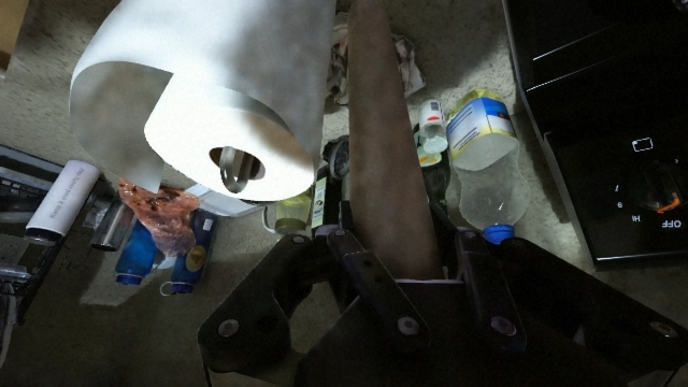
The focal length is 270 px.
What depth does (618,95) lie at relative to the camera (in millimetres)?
353

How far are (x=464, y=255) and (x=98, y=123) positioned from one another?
31.0cm

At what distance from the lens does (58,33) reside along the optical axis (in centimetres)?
42.8

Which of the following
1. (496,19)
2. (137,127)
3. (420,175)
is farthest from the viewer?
(496,19)

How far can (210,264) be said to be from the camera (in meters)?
0.97

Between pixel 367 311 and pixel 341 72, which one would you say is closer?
pixel 367 311

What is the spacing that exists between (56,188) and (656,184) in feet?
3.68

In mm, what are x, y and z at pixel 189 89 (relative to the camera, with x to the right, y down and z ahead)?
(-98, -66, 172)

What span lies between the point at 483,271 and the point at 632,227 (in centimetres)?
31.6

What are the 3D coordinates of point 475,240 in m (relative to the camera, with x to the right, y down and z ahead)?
(0.058, 0.021, 0.119)

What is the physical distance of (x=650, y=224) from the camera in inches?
10.82

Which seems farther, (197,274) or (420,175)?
(197,274)

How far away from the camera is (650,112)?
11.72 inches

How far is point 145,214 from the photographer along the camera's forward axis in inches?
32.91

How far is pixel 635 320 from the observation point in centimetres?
7.9

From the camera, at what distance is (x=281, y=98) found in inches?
6.82

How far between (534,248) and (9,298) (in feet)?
3.57
